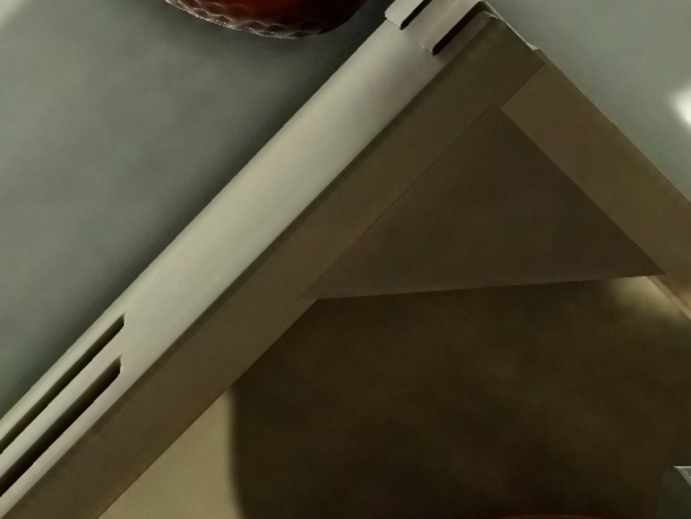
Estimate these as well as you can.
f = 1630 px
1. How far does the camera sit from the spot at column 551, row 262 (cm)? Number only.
19.7
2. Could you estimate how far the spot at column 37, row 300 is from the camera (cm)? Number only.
24.7
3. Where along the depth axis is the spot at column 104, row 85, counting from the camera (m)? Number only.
0.240
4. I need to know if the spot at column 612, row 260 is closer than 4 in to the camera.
no
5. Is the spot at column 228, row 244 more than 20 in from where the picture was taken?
no
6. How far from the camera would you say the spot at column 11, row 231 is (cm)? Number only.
24.4
